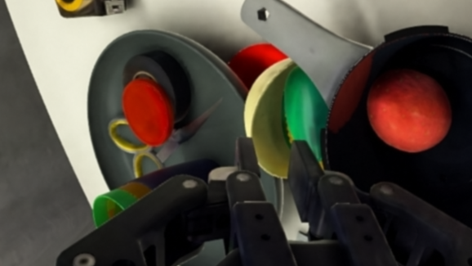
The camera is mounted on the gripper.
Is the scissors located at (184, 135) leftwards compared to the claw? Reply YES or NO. YES.
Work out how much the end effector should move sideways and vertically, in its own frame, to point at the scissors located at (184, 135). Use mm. 51 millimeters to the left / 59 millimeters down.
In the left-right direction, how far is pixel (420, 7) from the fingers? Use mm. 105 millimeters to the right.
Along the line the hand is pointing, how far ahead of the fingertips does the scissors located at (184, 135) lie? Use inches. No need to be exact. Around 7 inches.
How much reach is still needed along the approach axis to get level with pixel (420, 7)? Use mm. Around 65 millimeters.
